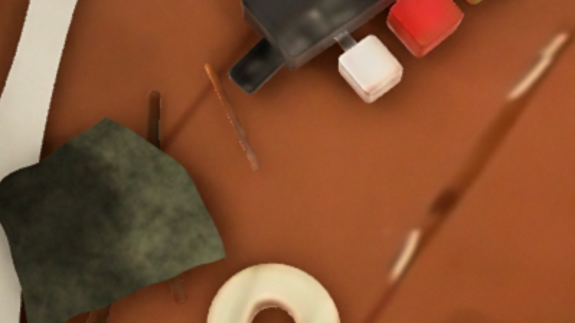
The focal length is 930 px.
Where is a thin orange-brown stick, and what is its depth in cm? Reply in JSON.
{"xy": [235, 124], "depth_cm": 21.9}
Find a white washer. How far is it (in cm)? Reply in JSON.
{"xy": [228, 319], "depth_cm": 20.8}
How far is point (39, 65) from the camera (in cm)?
22.2
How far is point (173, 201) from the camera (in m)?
0.211
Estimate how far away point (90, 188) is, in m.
0.211
